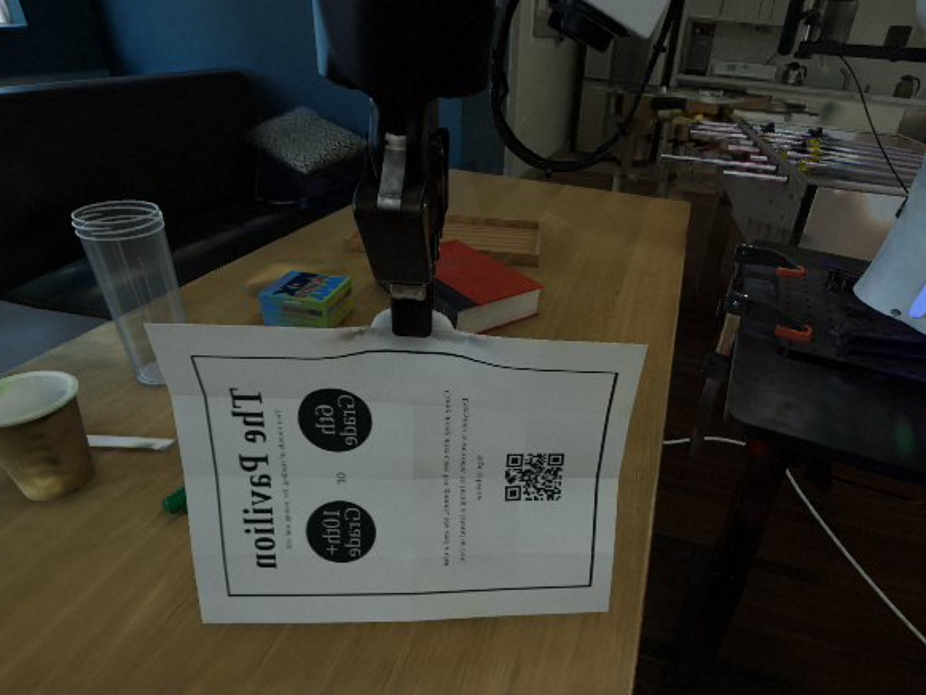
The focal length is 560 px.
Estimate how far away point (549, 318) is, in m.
0.883
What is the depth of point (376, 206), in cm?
22.6
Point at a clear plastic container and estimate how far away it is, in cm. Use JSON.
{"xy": [109, 235], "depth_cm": 56.1}
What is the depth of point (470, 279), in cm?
86.5
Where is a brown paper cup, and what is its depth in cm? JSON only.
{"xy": [48, 418], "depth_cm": 47.1}
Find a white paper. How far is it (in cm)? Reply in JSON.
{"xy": [281, 472], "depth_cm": 35.9}
